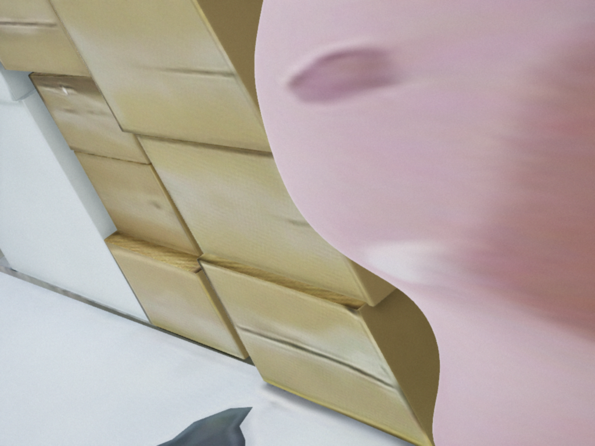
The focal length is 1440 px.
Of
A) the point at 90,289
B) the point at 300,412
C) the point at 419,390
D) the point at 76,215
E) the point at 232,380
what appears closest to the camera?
the point at 419,390

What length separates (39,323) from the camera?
4.150ft

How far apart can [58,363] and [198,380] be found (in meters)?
0.17

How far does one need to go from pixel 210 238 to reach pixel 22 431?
0.860ft

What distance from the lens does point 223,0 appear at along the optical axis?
0.76 metres

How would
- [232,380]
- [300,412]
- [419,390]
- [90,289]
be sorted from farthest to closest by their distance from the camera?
[90,289], [232,380], [300,412], [419,390]

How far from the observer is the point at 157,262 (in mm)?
1069

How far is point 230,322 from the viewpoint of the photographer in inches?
40.86

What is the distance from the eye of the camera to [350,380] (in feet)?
2.91

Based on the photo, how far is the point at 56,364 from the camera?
1.18m

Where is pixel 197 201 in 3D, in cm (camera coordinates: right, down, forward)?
(-6.5, -1.4, 93.0)

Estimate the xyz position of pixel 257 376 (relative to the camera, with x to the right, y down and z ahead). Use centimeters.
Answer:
(-2.9, 10.9, 102.4)

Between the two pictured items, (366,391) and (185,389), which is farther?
(185,389)

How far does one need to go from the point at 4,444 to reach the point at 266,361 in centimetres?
24.4

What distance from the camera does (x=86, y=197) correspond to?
112.7 cm

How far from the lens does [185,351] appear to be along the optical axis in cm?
110.2

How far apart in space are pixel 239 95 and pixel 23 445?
42.3cm

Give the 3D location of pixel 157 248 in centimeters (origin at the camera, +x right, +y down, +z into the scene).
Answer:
(-10.6, 1.9, 108.1)

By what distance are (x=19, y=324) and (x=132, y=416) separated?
26.8 centimetres

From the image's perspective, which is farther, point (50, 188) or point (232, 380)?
point (50, 188)

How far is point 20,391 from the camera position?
45.82 inches

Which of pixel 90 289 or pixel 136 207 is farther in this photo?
pixel 90 289
